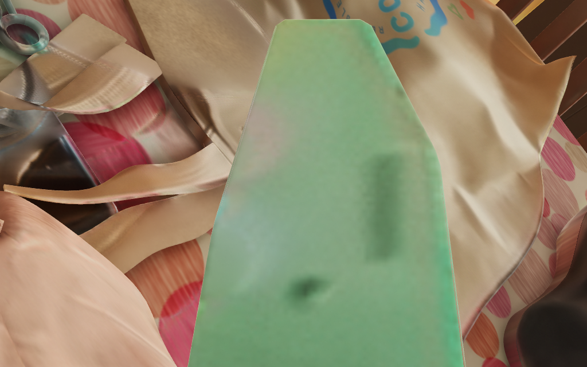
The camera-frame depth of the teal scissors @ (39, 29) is 330 mm.
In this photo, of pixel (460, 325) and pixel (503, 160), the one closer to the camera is pixel (460, 325).
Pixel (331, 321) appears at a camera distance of 95 mm.
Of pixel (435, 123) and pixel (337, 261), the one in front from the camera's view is pixel (337, 261).
